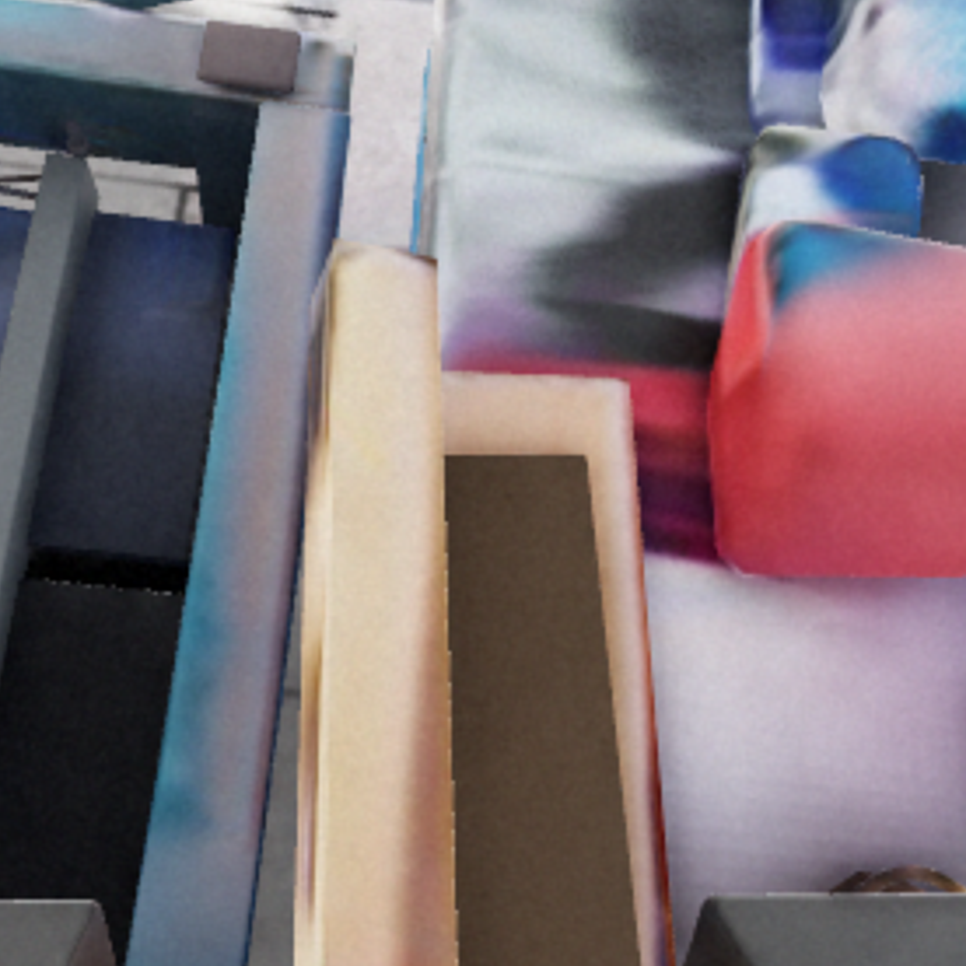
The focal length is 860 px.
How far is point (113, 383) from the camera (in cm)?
52.2
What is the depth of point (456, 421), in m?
0.24
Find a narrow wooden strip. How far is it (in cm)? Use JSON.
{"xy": [397, 645], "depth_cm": 15.5}
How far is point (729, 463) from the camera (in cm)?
25.3
